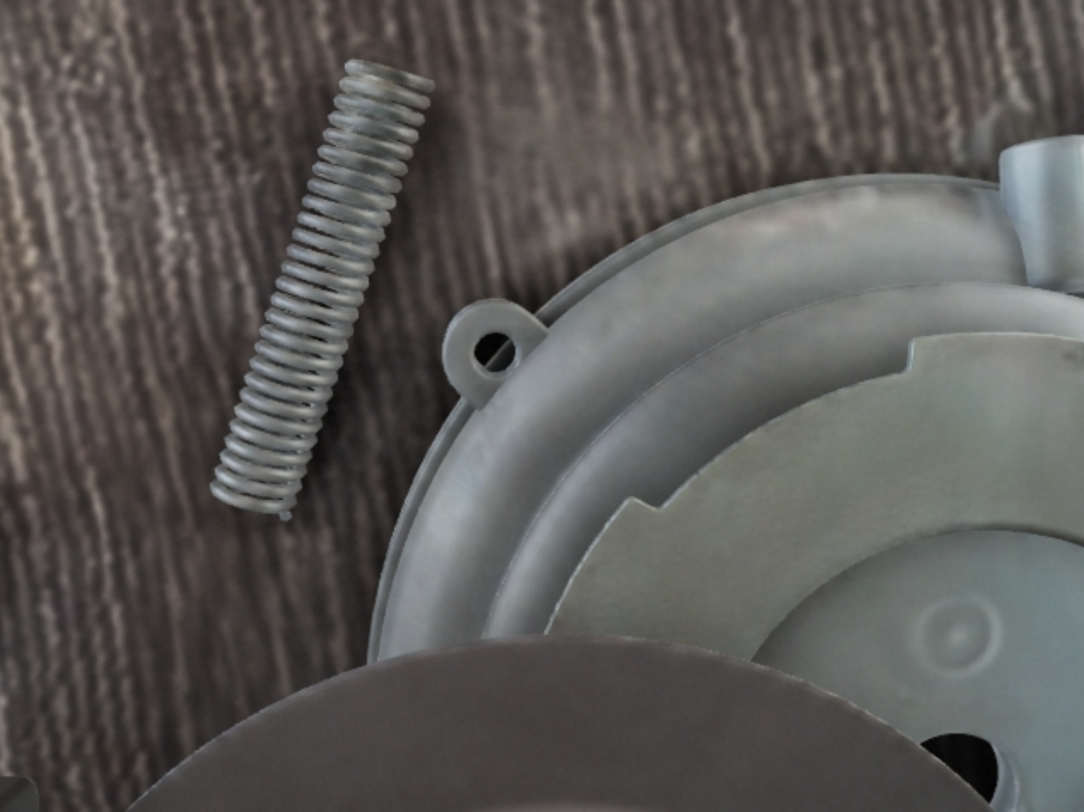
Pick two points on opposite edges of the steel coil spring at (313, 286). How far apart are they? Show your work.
Physical span ≈ 1.2 cm
Endpoints: (281, 276), (363, 302)
Span in pixels = √((363 − 281)² + (302 − 276)²) = 86 px
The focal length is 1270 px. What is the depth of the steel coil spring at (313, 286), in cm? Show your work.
Distance from the camera = focal length × physical span ÷ span in pixels = 1270 × 1.2 ÷ 86 = 17.7 cm
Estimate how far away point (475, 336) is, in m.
0.167
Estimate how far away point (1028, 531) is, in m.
0.143
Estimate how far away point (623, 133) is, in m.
0.177
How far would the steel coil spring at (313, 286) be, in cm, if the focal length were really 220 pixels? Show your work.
Distance from the camera = focal length × physical span ÷ span in pixels = 220 × 1.2 ÷ 86 = 3.1 cm
